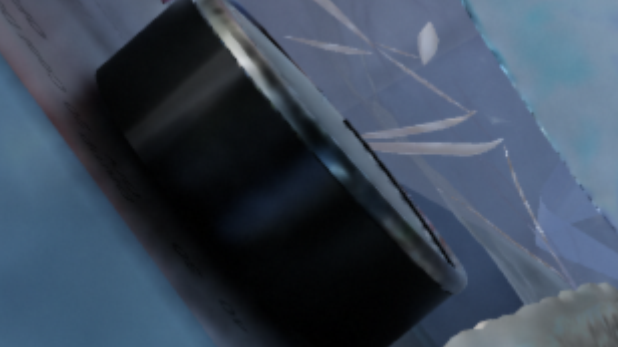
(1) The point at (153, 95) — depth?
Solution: That's 21.1 cm.
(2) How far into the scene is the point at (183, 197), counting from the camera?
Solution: I'd estimate 20.5 cm.
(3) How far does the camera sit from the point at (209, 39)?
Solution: 21.1 cm from the camera.
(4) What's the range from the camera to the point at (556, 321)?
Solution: It's about 18.0 cm away.
